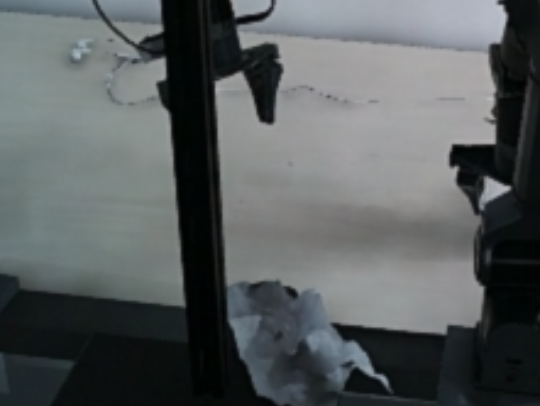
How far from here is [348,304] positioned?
1250 millimetres

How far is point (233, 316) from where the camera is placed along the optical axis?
1.22m

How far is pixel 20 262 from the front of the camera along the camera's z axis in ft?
4.38

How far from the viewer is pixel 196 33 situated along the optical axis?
0.91 meters

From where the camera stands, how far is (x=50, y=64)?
174.7 cm

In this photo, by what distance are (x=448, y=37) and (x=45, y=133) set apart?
62.3 centimetres

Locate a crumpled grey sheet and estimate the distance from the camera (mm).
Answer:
[272, 350], 1144 mm

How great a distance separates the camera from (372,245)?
1340 mm

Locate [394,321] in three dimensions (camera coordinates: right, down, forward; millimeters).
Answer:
(133, 127, 1222)

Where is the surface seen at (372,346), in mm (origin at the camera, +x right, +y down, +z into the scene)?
(105, 147, 1175)

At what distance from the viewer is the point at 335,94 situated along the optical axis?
1657 millimetres

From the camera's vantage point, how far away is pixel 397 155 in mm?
1510

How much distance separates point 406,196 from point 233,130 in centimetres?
27.9
